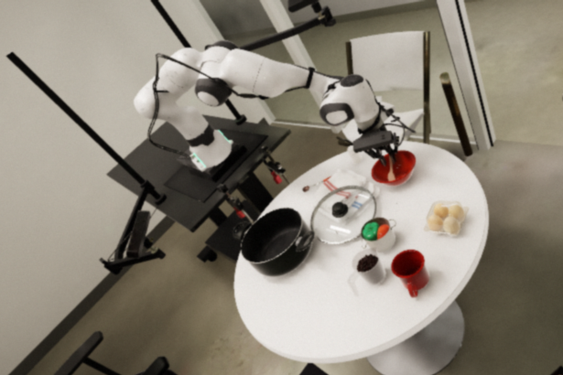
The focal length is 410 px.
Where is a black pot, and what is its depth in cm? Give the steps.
Pixel: (281, 233)
Edges: (243, 257), (308, 227)
Size in the image = √((308 - 243)² + (257 - 227)²) = 72 px
Actual size ≈ 25.2 cm
Depth = focal length × actual size / size in the image = 410 × 25.2 / 72 = 143.5 cm
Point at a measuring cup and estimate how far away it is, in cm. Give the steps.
Pixel: (373, 273)
Edges: (347, 281), (380, 260)
Size in the image = √((380 - 347)² + (281 - 260)²) = 39 px
Actual size ≈ 11.0 cm
Depth = focal length × actual size / size in the image = 410 × 11.0 / 39 = 115.6 cm
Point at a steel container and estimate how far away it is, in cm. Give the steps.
Pixel: (385, 241)
Edges: (360, 233), (395, 235)
Size in the image = √((395 - 360)² + (235 - 233)²) = 35 px
Actual size ≈ 10.6 cm
Depth = focal length × actual size / size in the image = 410 × 10.6 / 35 = 124.2 cm
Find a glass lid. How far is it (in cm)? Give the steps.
Pixel: (338, 217)
Edges: (318, 240), (368, 190)
Size in the image = √((368 - 318)² + (240 - 190)²) = 71 px
Actual size ≈ 24.7 cm
Depth = focal length × actual size / size in the image = 410 × 24.7 / 71 = 142.6 cm
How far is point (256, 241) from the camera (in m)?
1.51
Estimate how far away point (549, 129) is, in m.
2.26
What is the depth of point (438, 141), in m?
2.63
